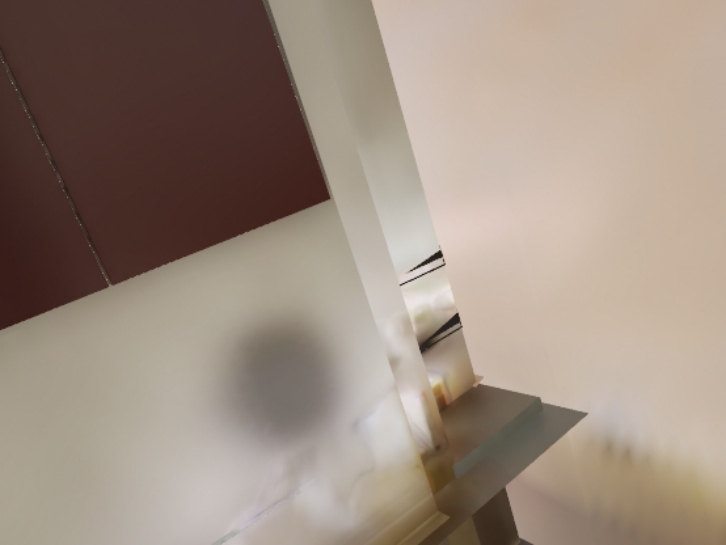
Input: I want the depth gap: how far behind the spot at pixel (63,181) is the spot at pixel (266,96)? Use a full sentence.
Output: Relative to the camera, the spot at pixel (266,96) is deeper than the spot at pixel (63,181) by 185 mm.
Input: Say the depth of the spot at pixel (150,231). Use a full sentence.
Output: In camera coordinates, the spot at pixel (150,231) has a depth of 915 mm.
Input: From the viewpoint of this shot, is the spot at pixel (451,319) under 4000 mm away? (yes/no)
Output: Yes.
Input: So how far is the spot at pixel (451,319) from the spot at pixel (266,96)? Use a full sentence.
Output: The distance separating the spot at pixel (451,319) and the spot at pixel (266,96) is roughly 1002 mm.
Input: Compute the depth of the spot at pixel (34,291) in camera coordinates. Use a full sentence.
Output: Along the camera's viewing axis, the spot at pixel (34,291) is 822 mm out.
